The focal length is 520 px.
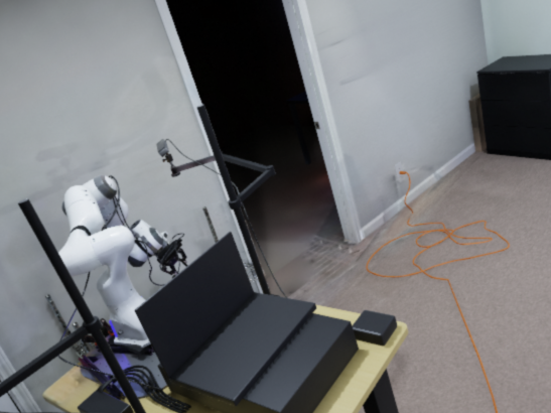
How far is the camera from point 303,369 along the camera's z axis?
1.373m

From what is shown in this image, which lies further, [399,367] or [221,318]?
[399,367]

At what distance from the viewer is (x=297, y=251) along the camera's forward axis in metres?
3.991

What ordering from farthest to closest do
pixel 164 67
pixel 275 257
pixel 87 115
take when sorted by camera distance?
pixel 275 257, pixel 164 67, pixel 87 115

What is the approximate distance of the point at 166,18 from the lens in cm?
264.2

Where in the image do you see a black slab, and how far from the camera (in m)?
[215,329], 1.603 m

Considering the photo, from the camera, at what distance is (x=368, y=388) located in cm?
138.8

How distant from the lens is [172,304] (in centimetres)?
147.3

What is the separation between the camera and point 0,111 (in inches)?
88.56

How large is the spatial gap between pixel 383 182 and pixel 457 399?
189.7 cm

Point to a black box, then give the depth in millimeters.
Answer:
[304, 356], 1417 millimeters

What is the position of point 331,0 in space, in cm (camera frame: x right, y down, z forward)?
(36.2, -131.9, 334.0)

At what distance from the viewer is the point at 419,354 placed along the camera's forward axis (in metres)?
2.674

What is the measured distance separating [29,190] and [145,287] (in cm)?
77.6

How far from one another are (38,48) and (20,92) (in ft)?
0.675

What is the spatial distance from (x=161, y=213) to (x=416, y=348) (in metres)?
1.514

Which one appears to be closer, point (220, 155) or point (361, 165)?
point (220, 155)

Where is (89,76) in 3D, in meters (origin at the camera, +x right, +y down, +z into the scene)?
(-0.864, -0.606, 2.458)

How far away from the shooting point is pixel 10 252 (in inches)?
92.82
